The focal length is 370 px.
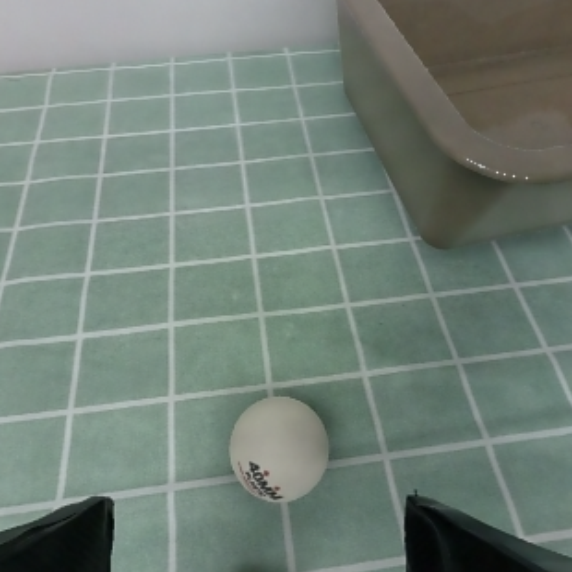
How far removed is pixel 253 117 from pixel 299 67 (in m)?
0.070

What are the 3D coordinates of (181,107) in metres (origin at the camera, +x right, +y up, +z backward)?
(-0.081, 0.133, -0.290)

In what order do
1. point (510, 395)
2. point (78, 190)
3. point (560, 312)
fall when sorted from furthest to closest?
point (78, 190), point (560, 312), point (510, 395)

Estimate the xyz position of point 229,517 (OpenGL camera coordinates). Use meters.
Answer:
(-0.025, -0.099, -0.152)

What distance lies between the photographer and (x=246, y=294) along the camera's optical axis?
207 mm

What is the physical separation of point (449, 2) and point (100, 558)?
37.1 cm

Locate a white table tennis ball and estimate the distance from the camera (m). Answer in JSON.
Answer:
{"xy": [272, 438], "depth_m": 0.132}

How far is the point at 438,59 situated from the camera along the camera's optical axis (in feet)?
1.024

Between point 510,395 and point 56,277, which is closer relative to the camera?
point 510,395

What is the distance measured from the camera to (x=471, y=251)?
22.5cm

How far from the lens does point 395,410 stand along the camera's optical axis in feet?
0.577

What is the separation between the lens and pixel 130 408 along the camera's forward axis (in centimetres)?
17.3

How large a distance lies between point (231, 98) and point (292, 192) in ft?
0.352

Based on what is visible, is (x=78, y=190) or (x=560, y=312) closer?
(x=560, y=312)

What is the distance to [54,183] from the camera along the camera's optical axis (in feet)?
0.813

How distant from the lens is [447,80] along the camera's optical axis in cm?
30.9

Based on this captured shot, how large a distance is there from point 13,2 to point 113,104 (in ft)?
0.304

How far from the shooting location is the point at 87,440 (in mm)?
166
